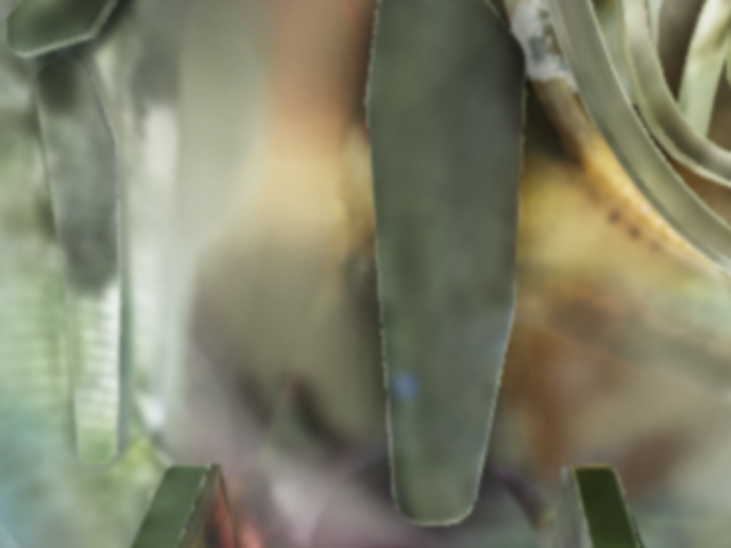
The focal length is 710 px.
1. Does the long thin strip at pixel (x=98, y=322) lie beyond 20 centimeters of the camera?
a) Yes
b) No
b) No
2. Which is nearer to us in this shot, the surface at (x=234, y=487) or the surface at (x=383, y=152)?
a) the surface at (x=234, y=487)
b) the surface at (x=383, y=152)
b) the surface at (x=383, y=152)
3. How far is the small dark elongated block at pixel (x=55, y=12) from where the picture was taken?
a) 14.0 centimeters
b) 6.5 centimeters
a) 14.0 centimeters
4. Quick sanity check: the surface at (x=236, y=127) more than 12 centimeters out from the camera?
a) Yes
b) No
a) Yes
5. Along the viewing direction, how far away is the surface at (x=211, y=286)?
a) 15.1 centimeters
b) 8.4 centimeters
a) 15.1 centimeters
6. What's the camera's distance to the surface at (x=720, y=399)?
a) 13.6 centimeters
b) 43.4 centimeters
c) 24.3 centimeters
a) 13.6 centimeters
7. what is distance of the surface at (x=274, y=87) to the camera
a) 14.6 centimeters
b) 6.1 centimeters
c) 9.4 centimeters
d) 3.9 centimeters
a) 14.6 centimeters
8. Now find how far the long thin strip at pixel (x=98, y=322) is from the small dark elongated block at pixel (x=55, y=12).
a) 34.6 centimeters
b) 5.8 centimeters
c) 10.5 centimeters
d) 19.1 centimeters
b) 5.8 centimeters
